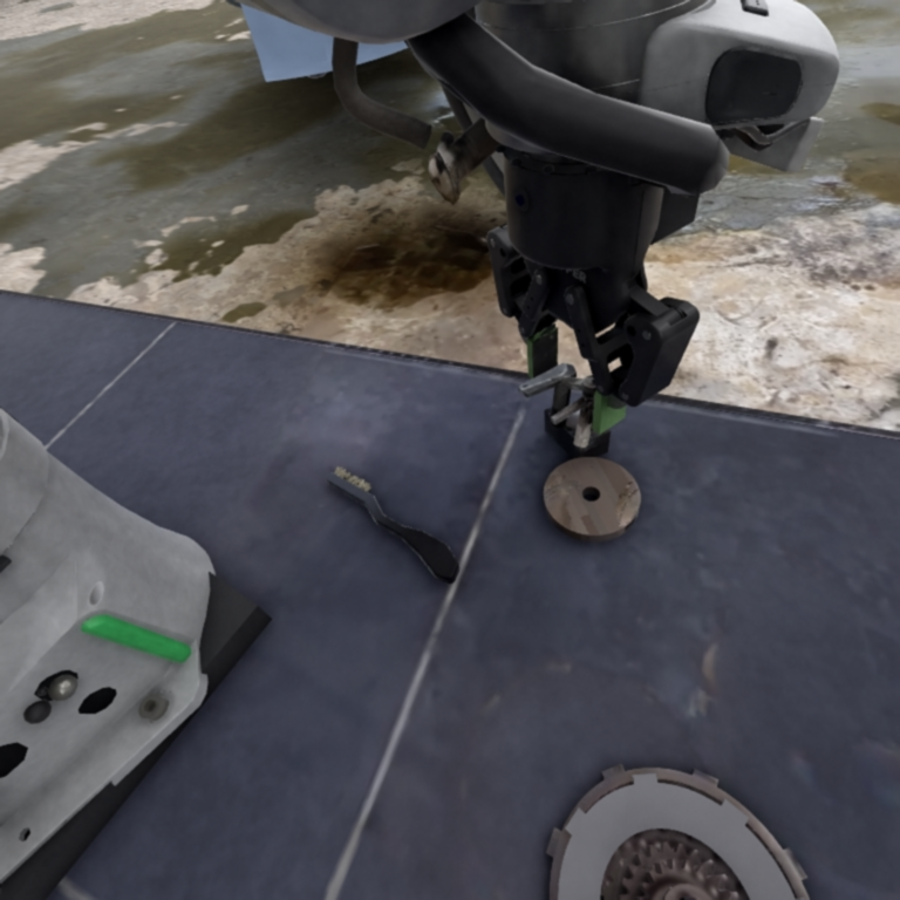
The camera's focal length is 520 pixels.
The true width of the small brown metal disc is 2.5 in.
Between the small brown metal disc and the single grey clutch ring, the more distant from the lens is the small brown metal disc.
The depth of the black handled wire brush is 13.5 in.
Measured from the camera, the grey metal mechanism is 13.6 in away.
